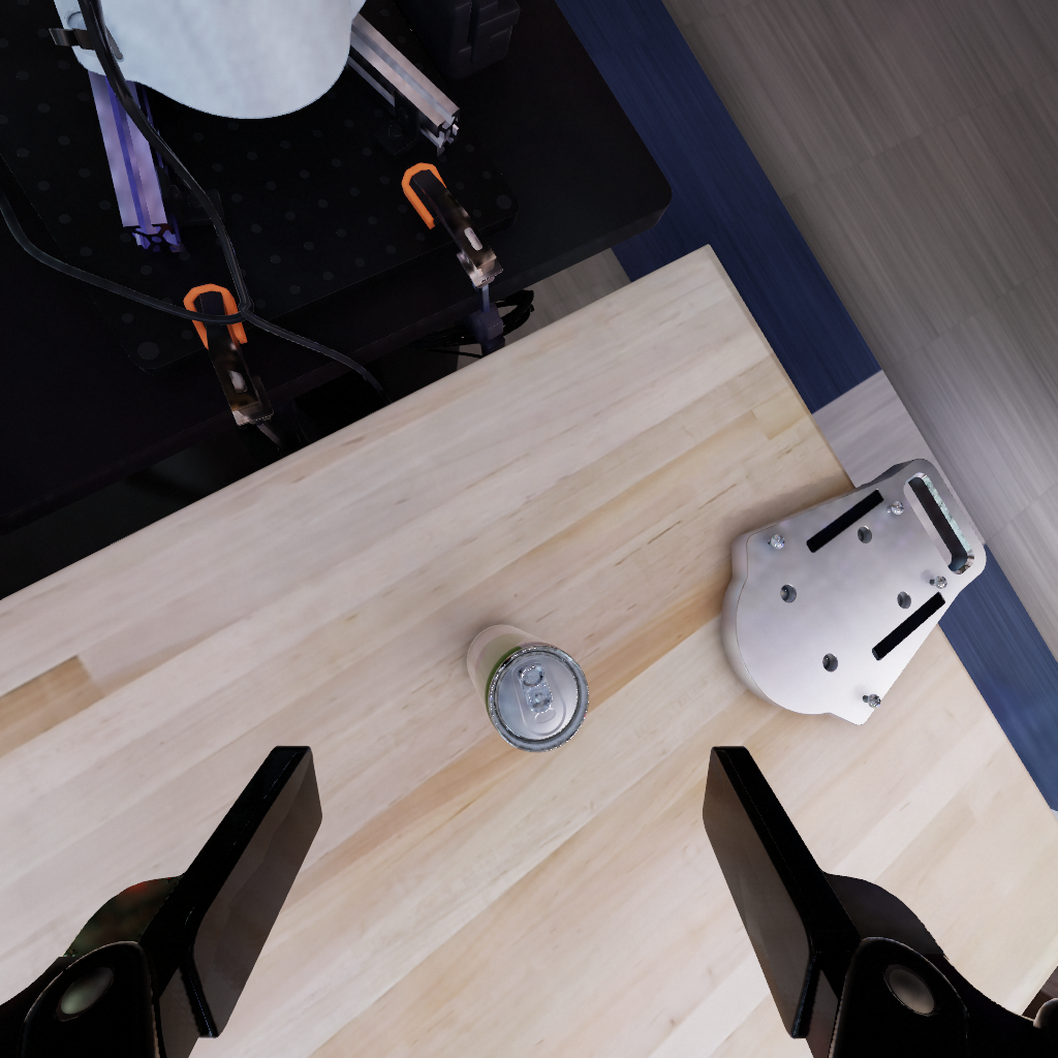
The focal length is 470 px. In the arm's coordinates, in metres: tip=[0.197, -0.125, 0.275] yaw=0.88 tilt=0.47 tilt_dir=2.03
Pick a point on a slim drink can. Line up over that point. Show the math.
Slim drink can: pixel (545, 690)
Spot straight below the gripper: (456, 635)
Error right in the image ≈ 0.036 m
Error up in the image ≈ -0.016 m
Image right, in the arm's axes = (cos(yaw), sin(yaw)) = (cos(0.88), sin(0.88)) = (0.637, 0.771)
Image up, in the arm's axes = (-sin(yaw), cos(yaw)) = (-0.771, 0.637)
Move = error right * image right + error up * image up = 0.036 * (0.637, 0.771) + (-0.016) * (-0.771, 0.637) = (0.035, 0.018) m
New position = tip + move = (0.197, -0.125) + (0.035, 0.018) = (0.232, -0.107) m
Length of the move = sqrt(0.035^2 + 0.018^2) = 0.039 m
Lined up before the move (within 0.02 m)? 0.039 >= 0.02, so no
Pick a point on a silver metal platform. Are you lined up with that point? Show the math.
Silver metal platform: pixel (856, 579)
Spot straight below the gripper: (456, 635)
Error right in the image ≈ 0.349 m
Error up in the image ≈ 0.044 m
Image right, in the arm's axes = (cos(yaw), sin(yaw)) = (cos(0.88), sin(0.88)) = (0.637, 0.771)
Image up, in the arm's axes = (-sin(yaw), cos(yaw)) = (-0.771, 0.637)
Move = error right * image right + error up * image up = 0.349 * (0.637, 0.771) + 0.044 * (-0.771, 0.637) = (0.188, 0.297) m
New position = tip + move = (0.197, -0.125) + (0.188, 0.297) = (0.385, 0.172) m
Length of the move = sqrt(0.188^2 + 0.297^2) = 0.352 m
Lined up (within 0.02 m)? 0.352 >= 0.02, so no
